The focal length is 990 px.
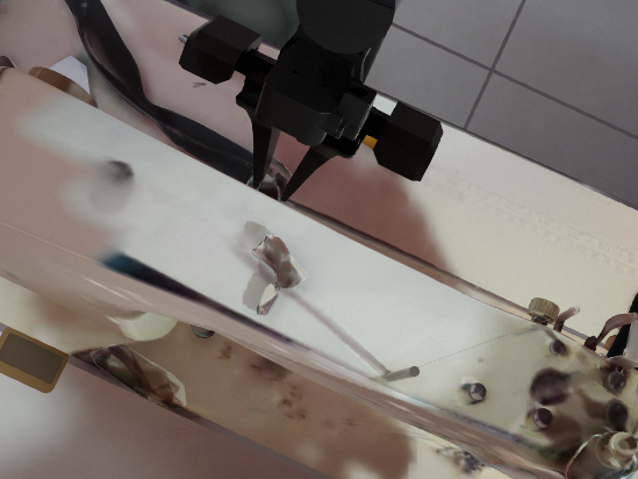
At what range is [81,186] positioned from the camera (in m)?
0.551

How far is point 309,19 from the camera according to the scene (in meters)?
0.571

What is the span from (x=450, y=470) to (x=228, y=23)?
36.5cm

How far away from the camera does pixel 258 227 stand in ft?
1.815

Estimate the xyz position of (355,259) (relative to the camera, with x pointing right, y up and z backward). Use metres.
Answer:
(0.020, -0.011, -0.553)

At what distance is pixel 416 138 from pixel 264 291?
0.621ft

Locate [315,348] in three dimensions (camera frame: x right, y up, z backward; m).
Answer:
(-0.002, -0.059, -0.540)

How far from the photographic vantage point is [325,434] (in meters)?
0.742

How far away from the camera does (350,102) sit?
61.8 cm

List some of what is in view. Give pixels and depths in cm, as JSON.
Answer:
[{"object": "light tan ribbed knob", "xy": [547, 311], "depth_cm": 63.8}, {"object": "black strip", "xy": [199, 137], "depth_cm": 77.7}]

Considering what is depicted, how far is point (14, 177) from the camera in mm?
550

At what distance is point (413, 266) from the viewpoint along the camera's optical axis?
77.5 centimetres

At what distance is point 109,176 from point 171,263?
0.200ft

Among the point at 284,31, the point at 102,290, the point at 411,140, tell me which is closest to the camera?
the point at 102,290

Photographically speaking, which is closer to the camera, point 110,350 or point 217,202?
point 217,202

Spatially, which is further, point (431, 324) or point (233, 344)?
point (233, 344)

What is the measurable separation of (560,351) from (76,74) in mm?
452

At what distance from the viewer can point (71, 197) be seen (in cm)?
54.9
